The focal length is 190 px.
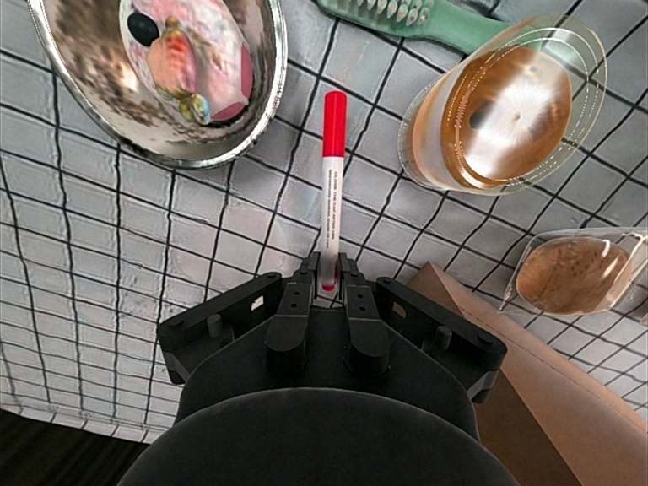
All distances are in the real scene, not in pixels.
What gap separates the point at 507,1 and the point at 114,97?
0.888 feet

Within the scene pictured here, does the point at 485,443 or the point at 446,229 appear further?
the point at 446,229

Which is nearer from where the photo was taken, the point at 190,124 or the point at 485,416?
the point at 485,416

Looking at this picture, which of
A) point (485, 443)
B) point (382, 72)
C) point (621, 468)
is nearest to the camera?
point (621, 468)

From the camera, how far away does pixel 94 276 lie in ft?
0.696

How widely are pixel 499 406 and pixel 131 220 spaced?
1.064 feet

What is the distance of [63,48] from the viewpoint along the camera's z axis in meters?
0.107

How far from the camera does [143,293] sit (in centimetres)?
22.1

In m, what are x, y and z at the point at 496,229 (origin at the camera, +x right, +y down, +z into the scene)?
(0.171, -0.013, 0.187)

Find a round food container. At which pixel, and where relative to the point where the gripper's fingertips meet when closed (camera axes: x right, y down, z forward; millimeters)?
(507, 90), offset (89, -97, -58)

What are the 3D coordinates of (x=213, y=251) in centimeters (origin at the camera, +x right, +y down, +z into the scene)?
(-11.8, 0.9, 20.1)

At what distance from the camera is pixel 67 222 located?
0.190 meters

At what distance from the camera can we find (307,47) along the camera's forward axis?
5.50 inches

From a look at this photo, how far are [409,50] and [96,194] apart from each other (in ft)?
0.977

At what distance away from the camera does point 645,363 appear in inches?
10.28

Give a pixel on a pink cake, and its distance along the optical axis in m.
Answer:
[199, 40], 0.104 m

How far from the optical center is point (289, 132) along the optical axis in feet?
0.524

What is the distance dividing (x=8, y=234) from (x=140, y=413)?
0.303m

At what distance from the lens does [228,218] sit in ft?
0.615

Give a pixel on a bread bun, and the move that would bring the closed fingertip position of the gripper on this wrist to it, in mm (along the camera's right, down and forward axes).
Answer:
(600, 274), offset (222, 7, 0)
